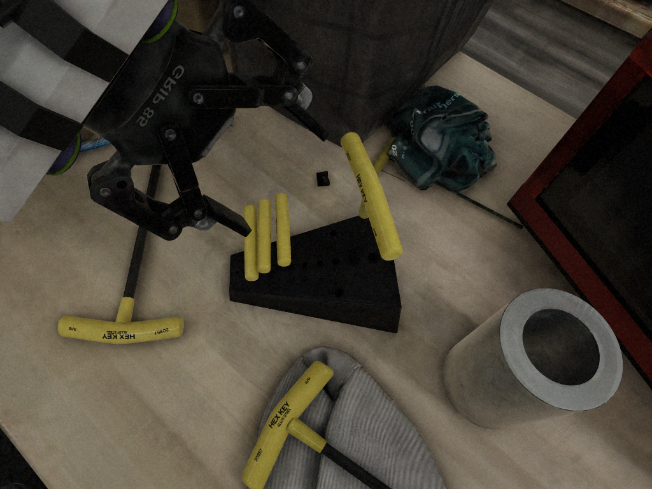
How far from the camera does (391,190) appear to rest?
60.1 cm

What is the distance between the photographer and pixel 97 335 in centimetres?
46.4

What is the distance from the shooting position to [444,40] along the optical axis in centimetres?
56.9

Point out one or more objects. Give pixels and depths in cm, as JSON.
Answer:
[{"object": "dark teal crumpled fabric", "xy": [430, 132], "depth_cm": 57.7}, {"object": "thickest small hex key", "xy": [284, 236], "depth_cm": 41.3}, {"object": "grey cylinder", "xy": [577, 368], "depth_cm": 37.6}]

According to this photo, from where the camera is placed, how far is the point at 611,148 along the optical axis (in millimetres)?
413

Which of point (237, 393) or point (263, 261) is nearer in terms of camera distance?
point (263, 261)

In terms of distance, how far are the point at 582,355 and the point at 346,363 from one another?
8.71 inches

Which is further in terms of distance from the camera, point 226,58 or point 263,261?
point 226,58

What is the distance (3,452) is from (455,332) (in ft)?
4.29

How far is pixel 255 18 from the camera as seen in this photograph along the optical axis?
0.765ft

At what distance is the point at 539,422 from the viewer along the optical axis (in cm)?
47.0

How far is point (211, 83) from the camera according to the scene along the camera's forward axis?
24.3 centimetres

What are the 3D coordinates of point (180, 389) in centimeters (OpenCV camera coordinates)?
(-15.4, 15.4, 46.1)

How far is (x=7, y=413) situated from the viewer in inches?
17.30

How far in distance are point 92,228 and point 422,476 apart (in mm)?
471

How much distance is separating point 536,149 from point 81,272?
0.65 m

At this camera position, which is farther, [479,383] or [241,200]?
[241,200]

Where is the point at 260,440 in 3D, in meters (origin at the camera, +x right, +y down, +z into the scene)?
(-0.062, 0.185, 0.409)
